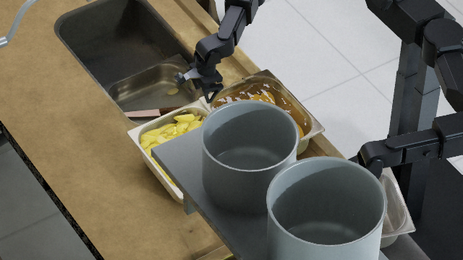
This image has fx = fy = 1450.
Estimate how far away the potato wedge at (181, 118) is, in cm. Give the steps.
Real size ≈ 6.3 cm
Edges: (174, 118), (194, 118)
Apparent size = 194 - 174 = 20 px
Depth = focal length × real size / apparent size = 1450 × 6.3 / 20 = 456.8 cm
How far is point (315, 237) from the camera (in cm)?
333.4
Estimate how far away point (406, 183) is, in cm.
504.7
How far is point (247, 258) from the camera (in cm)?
329.4
